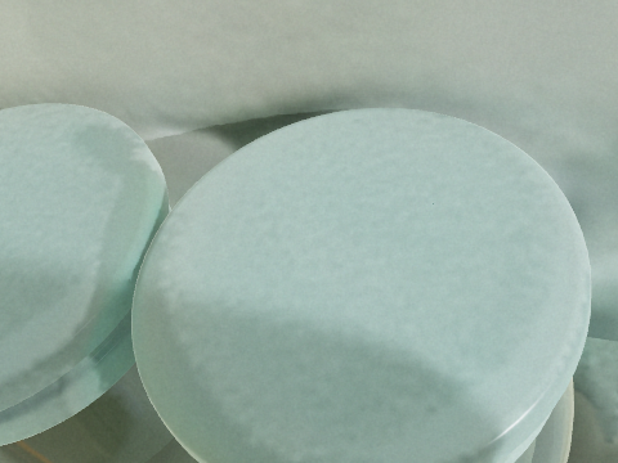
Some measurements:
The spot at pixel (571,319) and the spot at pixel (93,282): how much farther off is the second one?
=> 2.7 cm.
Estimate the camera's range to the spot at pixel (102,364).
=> 15.2 cm.
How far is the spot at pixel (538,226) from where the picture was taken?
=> 13.1 cm.
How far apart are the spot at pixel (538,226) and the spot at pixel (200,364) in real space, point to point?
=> 6.5 cm.
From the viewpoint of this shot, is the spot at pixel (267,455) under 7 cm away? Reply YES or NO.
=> NO.
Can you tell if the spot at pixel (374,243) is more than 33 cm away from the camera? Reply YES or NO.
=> NO.
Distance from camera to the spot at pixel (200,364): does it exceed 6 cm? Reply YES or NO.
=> YES.
